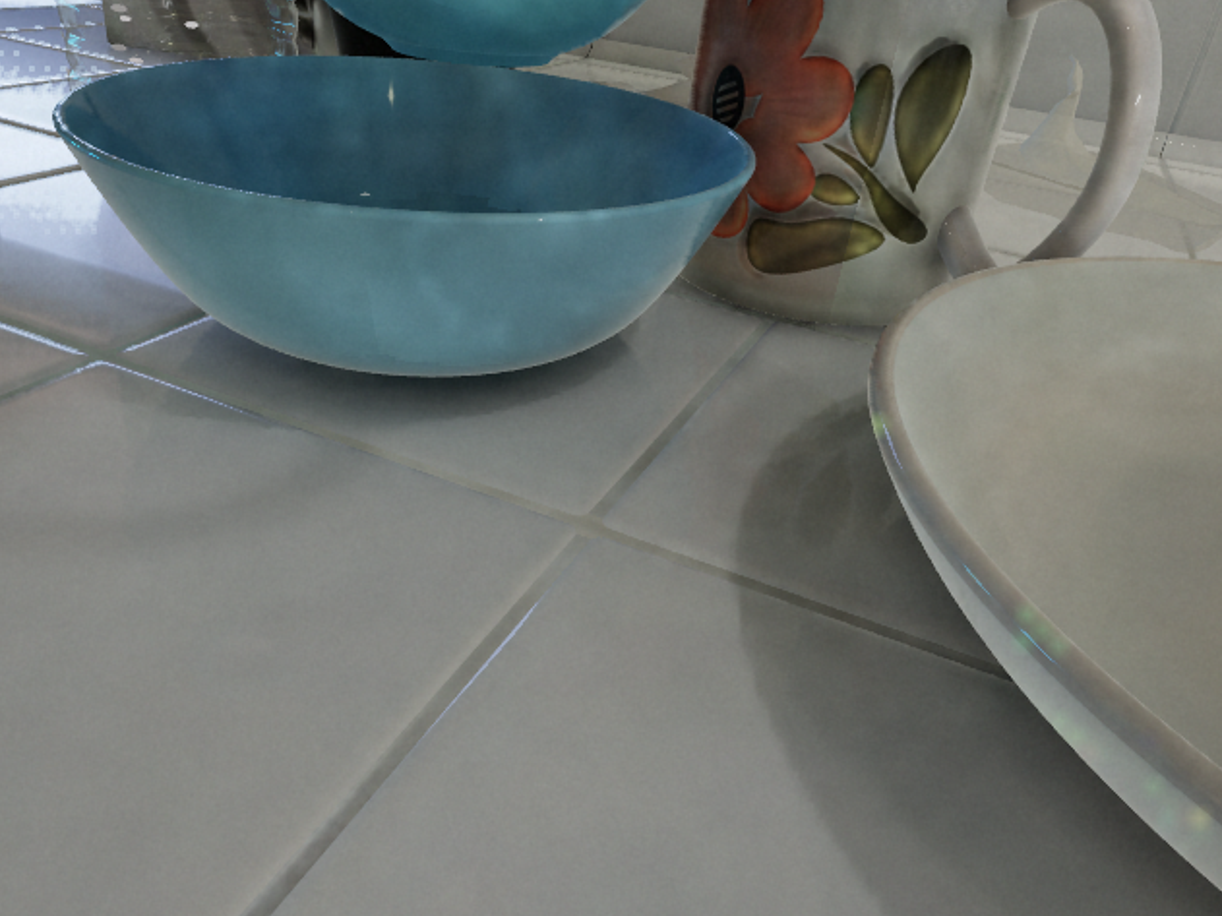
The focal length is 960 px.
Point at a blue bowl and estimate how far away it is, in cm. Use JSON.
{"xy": [388, 243], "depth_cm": 15.1}
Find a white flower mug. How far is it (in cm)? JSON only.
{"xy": [911, 0], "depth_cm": 21.0}
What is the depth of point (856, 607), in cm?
14.8
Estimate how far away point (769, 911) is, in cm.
10.2
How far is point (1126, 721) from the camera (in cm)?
8.4
